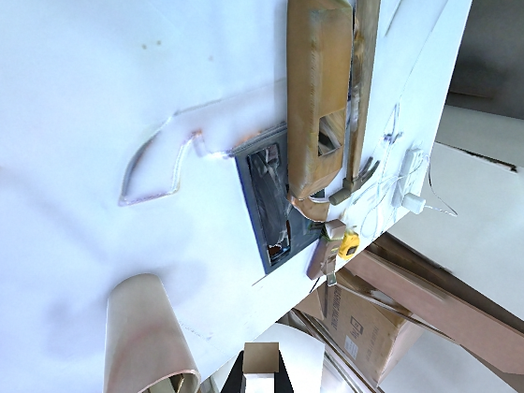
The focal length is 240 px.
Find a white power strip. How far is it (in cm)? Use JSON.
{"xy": [415, 158], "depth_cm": 53.6}
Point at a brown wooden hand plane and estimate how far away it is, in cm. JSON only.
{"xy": [321, 136], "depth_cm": 29.6}
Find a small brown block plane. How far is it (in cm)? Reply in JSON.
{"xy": [327, 260], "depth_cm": 46.5}
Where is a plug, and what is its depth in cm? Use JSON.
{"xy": [414, 199], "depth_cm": 56.2}
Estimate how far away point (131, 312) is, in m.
0.234
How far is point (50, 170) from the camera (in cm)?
19.3
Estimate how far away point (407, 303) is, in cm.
103.7
